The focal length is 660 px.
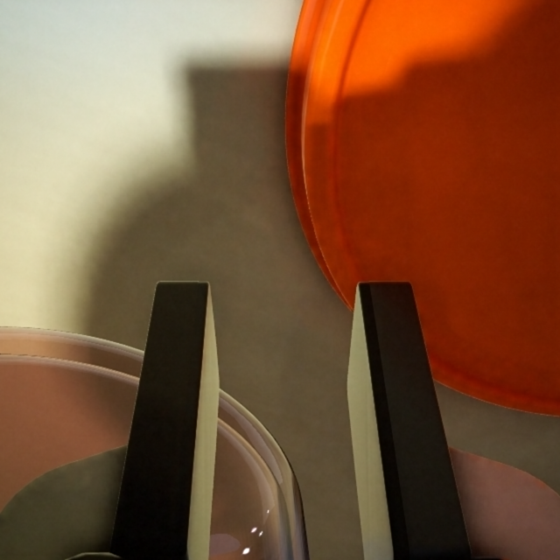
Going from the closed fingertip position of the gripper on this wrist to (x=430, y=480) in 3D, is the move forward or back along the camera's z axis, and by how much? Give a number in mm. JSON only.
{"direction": "back", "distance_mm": 30}

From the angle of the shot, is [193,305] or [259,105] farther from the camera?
[259,105]

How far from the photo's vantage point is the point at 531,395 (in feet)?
0.524

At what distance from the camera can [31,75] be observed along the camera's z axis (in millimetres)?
116

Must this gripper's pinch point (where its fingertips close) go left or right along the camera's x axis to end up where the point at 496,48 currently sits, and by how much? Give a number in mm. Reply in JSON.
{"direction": "right", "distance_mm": 34}

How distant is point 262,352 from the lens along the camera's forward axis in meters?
0.161

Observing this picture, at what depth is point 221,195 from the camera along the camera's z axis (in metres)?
0.132

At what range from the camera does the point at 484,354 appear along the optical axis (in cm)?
15.3

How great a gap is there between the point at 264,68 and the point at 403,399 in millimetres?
69

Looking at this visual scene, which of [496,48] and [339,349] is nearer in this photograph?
[496,48]

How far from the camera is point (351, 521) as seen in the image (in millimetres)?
212

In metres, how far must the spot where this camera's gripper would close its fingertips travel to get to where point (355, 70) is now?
0.046

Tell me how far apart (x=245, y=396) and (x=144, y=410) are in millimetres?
106

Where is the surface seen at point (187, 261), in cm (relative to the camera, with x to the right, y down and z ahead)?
(-2.0, -0.4, 14.3)

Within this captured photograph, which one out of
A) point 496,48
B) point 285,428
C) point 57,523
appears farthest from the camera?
point 285,428

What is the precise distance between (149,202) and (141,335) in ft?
0.126

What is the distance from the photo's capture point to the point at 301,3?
108mm

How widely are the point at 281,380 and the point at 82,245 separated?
0.198 ft

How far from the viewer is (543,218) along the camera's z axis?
0.128m

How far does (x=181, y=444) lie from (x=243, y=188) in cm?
7.4

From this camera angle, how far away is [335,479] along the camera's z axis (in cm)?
19.7

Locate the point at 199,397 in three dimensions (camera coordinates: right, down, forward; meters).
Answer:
(-0.009, 0.012, 0.070)

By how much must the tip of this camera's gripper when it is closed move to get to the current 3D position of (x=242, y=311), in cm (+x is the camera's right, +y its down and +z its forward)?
(-1.0, 0.0, 6.1)

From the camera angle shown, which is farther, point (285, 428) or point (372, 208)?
point (285, 428)

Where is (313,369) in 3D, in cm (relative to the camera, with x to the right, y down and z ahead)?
(0.8, 2.2, 16.5)

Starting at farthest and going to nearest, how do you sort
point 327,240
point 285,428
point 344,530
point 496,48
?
point 344,530 > point 285,428 > point 327,240 > point 496,48

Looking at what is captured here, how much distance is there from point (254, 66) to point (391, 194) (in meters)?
0.035
